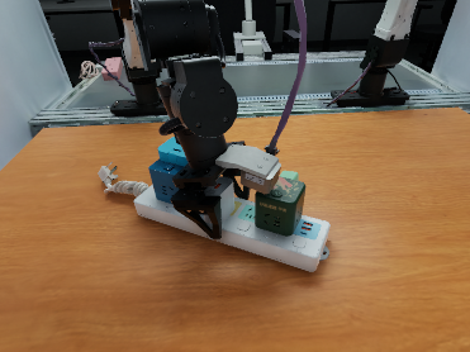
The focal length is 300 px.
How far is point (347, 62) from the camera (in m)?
1.165
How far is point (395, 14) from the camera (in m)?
0.664
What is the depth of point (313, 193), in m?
0.532
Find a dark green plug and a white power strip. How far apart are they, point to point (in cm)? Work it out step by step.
Dark green plug: pixel (267, 217), depth ≈ 40.1 cm
White power strip: pixel (302, 252), depth ≈ 38.8 cm
Gap in the image plane ≈ 6.3 cm
Depth gap = 40.1 − 38.8 = 1.3 cm
Straight-line distance = √(gap in the image plane² + depth gap²) = √(6.3² + 1.3²) = 6.4 cm
